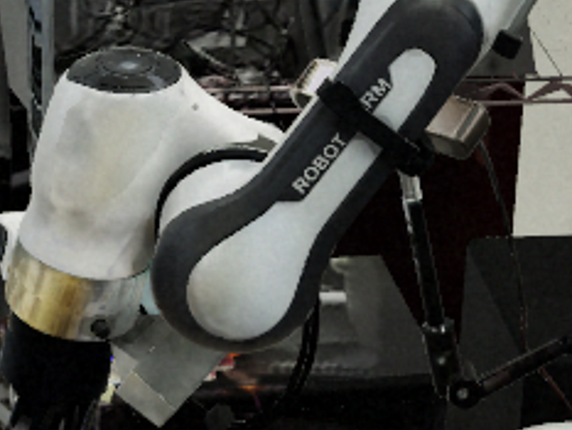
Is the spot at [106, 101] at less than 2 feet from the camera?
no
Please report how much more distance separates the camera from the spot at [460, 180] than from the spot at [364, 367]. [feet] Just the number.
2.2
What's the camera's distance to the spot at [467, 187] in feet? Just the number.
11.4
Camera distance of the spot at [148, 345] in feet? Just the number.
5.0
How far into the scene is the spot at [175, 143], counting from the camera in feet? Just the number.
4.8
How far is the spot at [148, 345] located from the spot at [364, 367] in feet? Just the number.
4.3
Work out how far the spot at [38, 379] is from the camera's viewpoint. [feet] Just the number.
5.0
